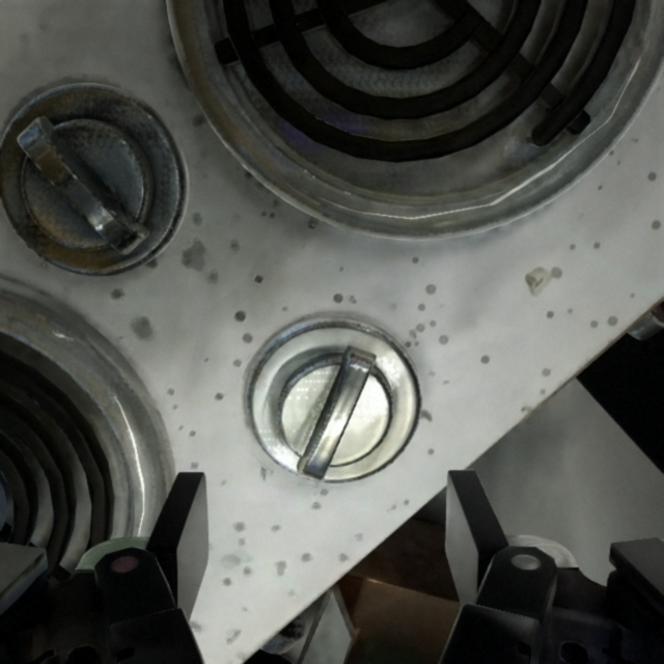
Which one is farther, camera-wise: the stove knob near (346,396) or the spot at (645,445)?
spot at (645,445)
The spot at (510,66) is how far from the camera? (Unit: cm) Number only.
20
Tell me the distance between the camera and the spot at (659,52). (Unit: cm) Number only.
20
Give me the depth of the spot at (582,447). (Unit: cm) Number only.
86
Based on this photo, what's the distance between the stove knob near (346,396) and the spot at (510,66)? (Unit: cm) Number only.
10
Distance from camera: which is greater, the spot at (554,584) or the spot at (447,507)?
spot at (447,507)
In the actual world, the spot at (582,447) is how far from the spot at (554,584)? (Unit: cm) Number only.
77
